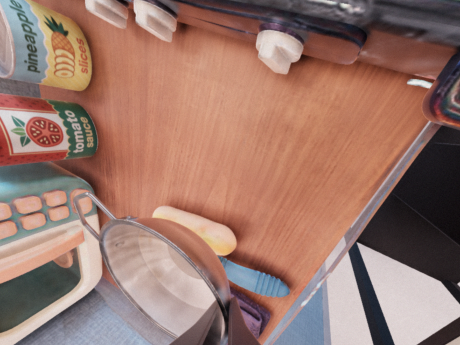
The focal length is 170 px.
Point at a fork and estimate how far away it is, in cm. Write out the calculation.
Pixel: (240, 272)
Edges: (247, 289), (255, 270)
Apparent size = sqrt((255 - 247)^2 + (289 - 270)^2) = 21 px
Real size ≈ 2.1 cm
Distance from the camera = focal length * real size / apparent size = 170 * 2.1 / 21 = 17.0 cm
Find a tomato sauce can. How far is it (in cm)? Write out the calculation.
Pixel: (47, 122)
Edges: (25, 163), (33, 97)
Apparent size = sqrt((33 - 25)^2 + (163 - 97)^2) = 66 px
Real size ≈ 6.7 cm
Distance from the camera = focal length * real size / apparent size = 170 * 6.7 / 66 = 17.3 cm
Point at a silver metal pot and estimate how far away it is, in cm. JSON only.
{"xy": [146, 260], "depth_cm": 13.8}
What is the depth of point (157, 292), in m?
0.14
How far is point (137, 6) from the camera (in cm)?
11.0
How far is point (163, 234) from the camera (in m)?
0.08
